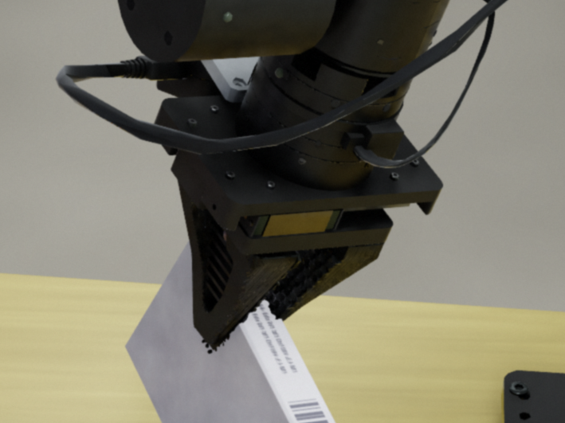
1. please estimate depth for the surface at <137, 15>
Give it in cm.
Looks like 101.7 centimetres.
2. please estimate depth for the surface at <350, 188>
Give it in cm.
Looks like 109.3 centimetres.
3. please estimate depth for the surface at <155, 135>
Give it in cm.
Looks like 103.6 centimetres.
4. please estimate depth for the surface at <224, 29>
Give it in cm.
Looks like 99.4 centimetres.
